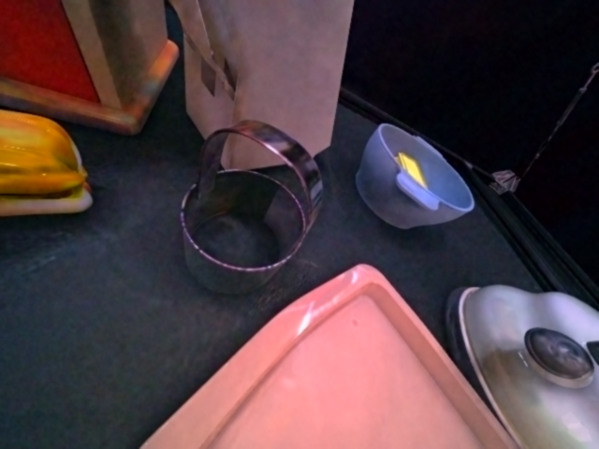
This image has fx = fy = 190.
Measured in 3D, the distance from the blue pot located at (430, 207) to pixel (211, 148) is 14.8 cm.
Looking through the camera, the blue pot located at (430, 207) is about 13.8 cm away.
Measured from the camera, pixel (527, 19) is 27.0 cm away.
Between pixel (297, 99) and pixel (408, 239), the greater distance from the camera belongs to pixel (408, 239).
